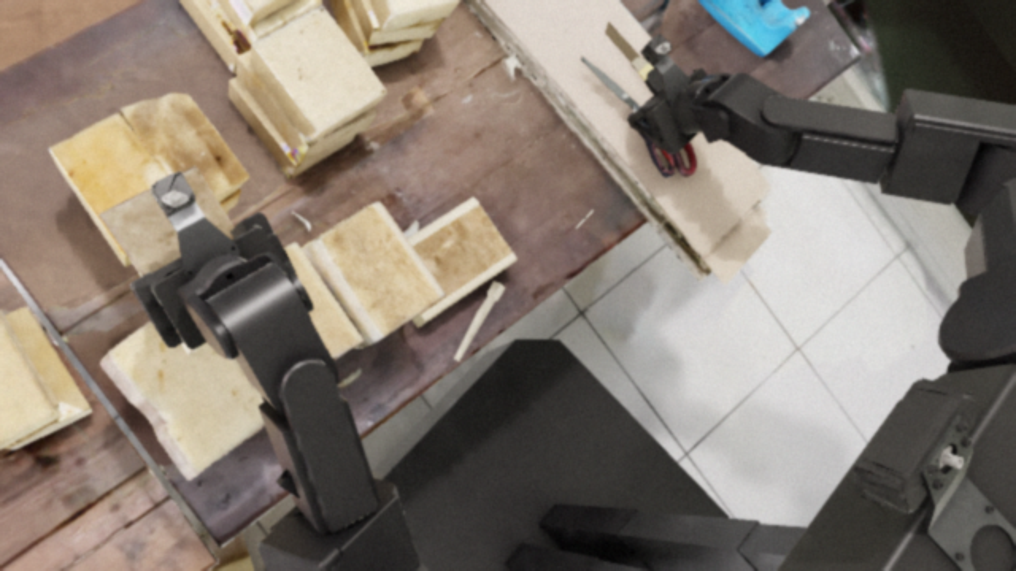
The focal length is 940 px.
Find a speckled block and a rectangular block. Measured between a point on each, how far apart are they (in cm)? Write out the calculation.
Speckled block: pixel (319, 56), depth ≈ 107.4 cm
Rectangular block: pixel (362, 262), depth ≈ 99.2 cm
Difference in the image plane ≈ 24.5 cm
Depth difference = 107.4 - 99.2 = 8.2 cm
Straight-line distance = √(difference in the image plane² + depth difference²) = √(24.5² + 8.2²) = 25.8 cm
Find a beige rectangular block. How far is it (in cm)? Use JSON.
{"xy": [259, 94], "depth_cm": 111.6}
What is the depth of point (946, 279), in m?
2.294
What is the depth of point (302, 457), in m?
0.732
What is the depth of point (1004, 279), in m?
0.794
